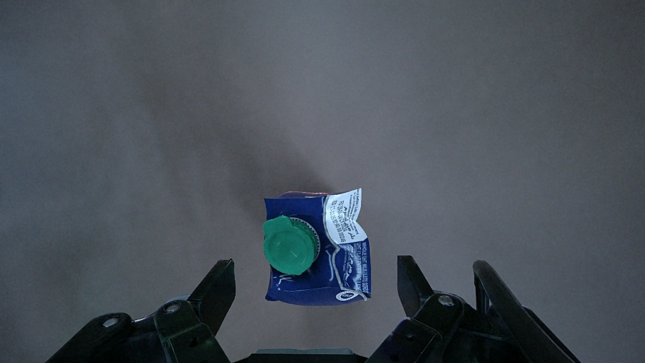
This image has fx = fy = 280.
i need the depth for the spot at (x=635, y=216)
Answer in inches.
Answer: 14.1 inches
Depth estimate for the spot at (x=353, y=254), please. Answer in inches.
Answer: 6.6 inches
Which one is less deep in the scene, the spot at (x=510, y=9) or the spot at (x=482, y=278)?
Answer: the spot at (x=482, y=278)
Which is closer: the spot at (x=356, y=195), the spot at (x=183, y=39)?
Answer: the spot at (x=356, y=195)
